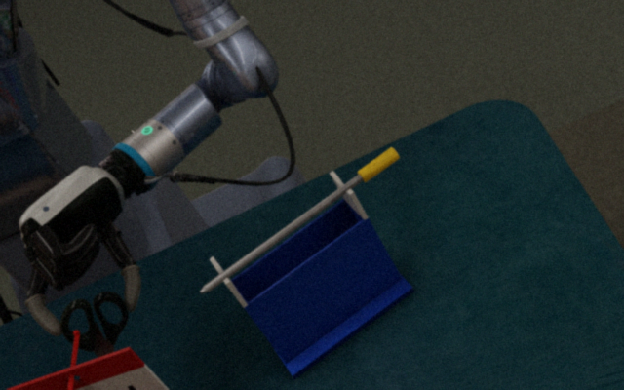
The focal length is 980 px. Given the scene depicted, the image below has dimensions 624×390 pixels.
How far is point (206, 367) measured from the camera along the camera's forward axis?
1.113 meters

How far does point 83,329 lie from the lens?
4.077 ft

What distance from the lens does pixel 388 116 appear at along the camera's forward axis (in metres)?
2.471

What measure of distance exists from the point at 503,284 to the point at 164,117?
15.49 inches

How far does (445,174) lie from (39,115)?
1.751 ft

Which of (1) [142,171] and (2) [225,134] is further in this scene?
(2) [225,134]

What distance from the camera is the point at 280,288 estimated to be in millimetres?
999

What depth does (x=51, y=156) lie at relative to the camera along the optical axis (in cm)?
137.0

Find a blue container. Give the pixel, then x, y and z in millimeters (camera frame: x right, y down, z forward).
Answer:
(307, 297), at (-5, 107, 1022)

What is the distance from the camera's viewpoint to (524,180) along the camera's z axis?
110.7 cm

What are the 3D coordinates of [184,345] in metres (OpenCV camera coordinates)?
(-0.149, 0.176, 1.150)

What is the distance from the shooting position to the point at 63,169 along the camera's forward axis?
1.390 metres

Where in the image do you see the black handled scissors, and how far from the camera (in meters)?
[98,344], 0.987 meters

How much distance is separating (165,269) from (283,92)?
1.523m

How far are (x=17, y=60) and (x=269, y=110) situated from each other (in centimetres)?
147.2

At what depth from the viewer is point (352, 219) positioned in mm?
1054

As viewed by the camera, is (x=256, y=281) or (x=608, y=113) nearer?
(x=256, y=281)

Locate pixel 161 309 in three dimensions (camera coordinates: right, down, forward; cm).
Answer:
(-18.5, 14.1, 120.8)

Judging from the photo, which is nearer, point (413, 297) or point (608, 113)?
point (413, 297)

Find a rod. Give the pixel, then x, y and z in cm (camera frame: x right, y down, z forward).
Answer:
(387, 160), at (7.7, -3.5, 100.0)
